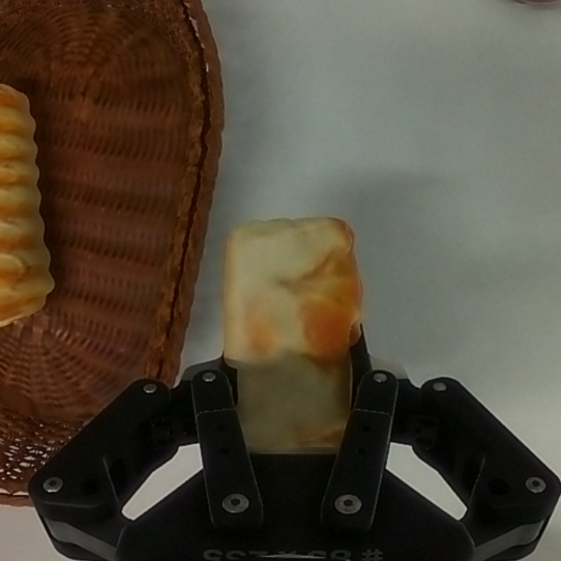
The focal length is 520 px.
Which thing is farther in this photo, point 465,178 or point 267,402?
point 465,178

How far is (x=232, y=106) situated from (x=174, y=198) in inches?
2.62

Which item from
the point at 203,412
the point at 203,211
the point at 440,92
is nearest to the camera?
the point at 203,412

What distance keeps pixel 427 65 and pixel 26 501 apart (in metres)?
0.359

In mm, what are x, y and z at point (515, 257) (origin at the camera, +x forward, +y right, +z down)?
(305, 150, -13)

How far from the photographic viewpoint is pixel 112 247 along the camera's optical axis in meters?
0.307

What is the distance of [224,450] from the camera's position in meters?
0.127

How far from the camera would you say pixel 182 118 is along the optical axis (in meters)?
0.297

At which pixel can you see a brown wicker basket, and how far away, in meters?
(104,130), 0.300 meters

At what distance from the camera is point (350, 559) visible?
101mm

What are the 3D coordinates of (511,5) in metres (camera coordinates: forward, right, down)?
(0.289, 0.156, -0.183)

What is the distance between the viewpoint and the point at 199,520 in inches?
4.43

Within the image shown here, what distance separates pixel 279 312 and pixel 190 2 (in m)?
0.161

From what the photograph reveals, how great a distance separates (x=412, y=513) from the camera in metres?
0.112

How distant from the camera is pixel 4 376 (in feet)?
1.040

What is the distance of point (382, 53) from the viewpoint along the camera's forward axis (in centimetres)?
29.5

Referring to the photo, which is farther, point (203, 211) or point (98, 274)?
point (98, 274)

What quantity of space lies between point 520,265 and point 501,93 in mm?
112
